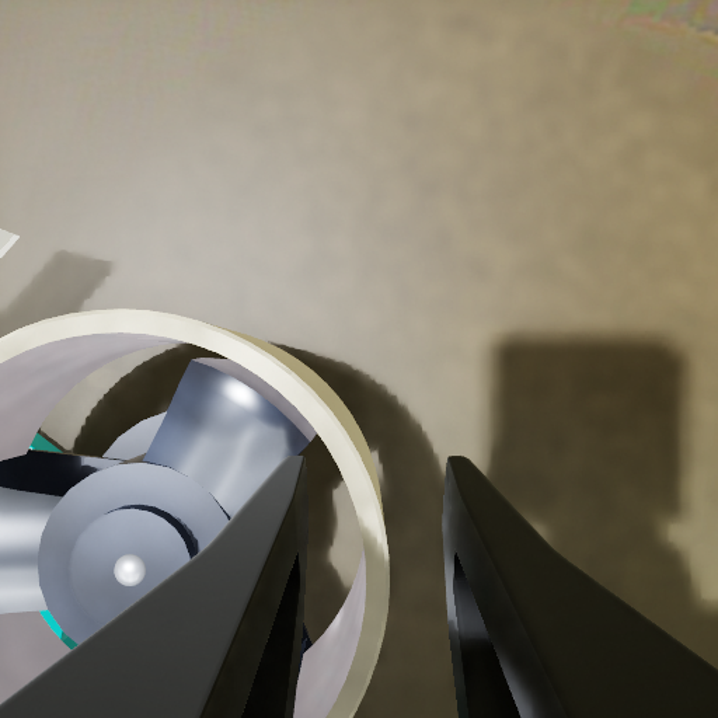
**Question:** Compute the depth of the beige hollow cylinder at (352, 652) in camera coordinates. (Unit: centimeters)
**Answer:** 11.8 cm

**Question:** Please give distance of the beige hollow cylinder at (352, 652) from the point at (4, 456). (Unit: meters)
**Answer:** 0.084 m

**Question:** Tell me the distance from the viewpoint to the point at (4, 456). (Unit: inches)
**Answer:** 6.0 in

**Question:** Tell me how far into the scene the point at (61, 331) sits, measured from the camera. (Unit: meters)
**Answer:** 0.115 m

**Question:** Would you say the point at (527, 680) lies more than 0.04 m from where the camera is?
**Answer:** yes

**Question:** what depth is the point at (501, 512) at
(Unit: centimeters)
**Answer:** 8.9 cm

